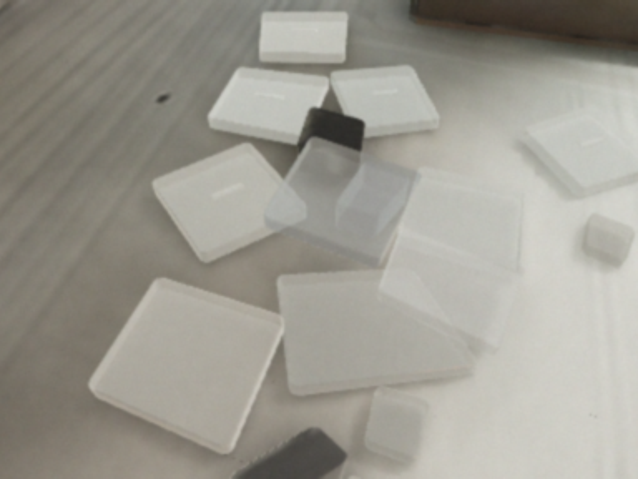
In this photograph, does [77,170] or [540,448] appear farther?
[77,170]

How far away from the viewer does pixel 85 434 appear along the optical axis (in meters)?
0.120

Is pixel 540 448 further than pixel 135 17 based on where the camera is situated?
No

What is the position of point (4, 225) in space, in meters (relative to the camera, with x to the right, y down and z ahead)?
(-0.087, -0.004, 0.158)

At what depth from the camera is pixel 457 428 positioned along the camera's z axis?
0.119m

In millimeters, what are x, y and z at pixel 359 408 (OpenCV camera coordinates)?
(9, 38, 123)

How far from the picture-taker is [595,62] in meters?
0.219

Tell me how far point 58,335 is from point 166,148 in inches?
2.75

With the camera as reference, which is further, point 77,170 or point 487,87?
point 487,87

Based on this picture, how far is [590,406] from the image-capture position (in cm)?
12.2

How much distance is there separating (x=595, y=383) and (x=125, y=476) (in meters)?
0.108

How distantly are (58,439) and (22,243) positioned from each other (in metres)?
0.060

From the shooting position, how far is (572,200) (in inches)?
6.54

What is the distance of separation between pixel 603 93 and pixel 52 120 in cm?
20.1

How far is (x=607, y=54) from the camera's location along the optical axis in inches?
8.78

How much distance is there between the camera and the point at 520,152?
7.12 inches

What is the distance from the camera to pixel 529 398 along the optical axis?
0.406ft
